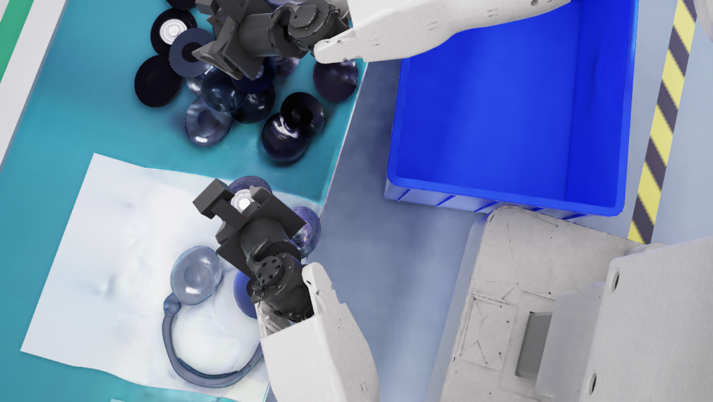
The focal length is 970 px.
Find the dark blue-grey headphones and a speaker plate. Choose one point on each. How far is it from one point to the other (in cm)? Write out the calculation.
Dark blue-grey headphones: pixel (191, 281), depth ≈ 136.2 cm
Speaker plate: pixel (152, 80), depth ≈ 143.4 cm
Gap in the image plane ≈ 29.3 cm
Depth gap = 143.4 - 136.2 = 7.2 cm
Total distance = √(gap in the image plane² + depth gap²) = √(29.3² + 7.2²) = 30.2 cm
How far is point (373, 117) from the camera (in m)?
2.170
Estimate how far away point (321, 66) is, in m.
1.465
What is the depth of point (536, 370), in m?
1.675
